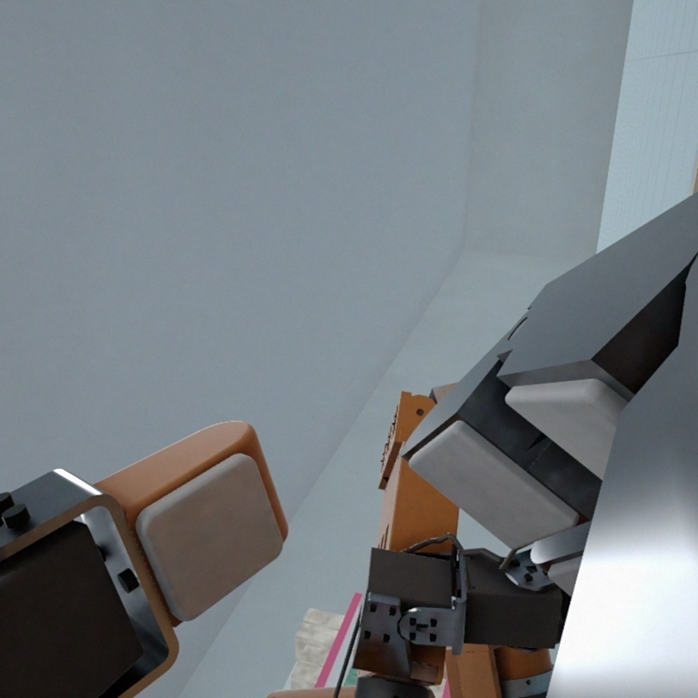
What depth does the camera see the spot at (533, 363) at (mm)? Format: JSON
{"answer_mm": 85}
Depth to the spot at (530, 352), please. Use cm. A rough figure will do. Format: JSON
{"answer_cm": 9}
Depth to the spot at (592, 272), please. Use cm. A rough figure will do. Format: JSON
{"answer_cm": 9}
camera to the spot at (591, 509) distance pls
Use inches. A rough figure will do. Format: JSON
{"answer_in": 5}
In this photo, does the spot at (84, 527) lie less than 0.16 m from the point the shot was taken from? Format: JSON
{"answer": true}
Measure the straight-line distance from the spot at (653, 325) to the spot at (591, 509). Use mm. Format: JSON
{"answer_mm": 64}
